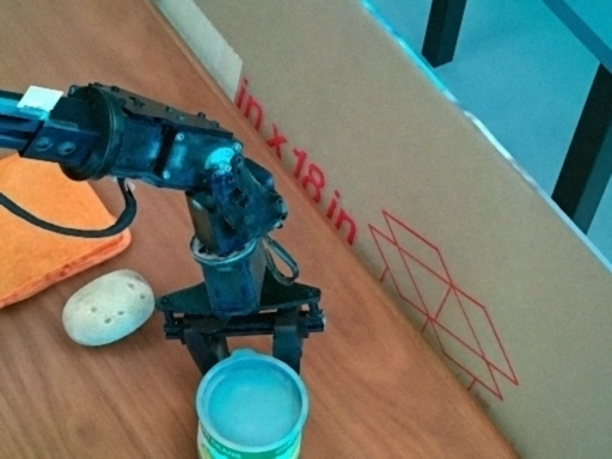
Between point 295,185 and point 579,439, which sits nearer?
point 579,439

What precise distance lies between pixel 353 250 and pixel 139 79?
21.3 cm

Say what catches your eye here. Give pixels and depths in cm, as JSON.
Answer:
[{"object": "potato like stone", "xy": [109, 298], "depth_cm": 85.8}]

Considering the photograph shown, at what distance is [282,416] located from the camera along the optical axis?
0.804 m

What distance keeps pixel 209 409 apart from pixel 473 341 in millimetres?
178

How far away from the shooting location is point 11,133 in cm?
66.2

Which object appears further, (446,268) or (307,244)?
(307,244)

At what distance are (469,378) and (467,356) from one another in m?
0.016

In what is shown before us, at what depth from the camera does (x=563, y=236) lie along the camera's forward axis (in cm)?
76.6

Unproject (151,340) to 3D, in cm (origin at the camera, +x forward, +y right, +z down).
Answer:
(88.3, -10.0, 7.1)

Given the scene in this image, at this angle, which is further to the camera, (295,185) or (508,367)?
(295,185)

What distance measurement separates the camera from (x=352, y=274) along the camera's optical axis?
36.46 inches

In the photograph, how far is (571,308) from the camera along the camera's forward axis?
0.779 metres

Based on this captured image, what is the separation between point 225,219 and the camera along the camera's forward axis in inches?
29.90

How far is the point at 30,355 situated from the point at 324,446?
0.641ft

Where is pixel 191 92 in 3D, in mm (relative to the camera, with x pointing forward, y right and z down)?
(1011, -84, -101)

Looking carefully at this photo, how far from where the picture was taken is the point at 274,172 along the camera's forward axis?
3.191ft

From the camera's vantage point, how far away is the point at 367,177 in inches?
35.71
